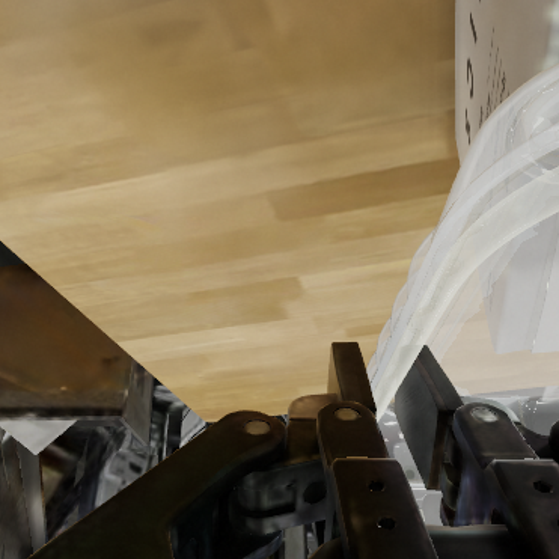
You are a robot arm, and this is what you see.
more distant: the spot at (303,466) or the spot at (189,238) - the spot at (189,238)
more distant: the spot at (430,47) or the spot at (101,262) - the spot at (101,262)
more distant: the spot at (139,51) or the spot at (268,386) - the spot at (268,386)
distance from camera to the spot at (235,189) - 12.8 inches
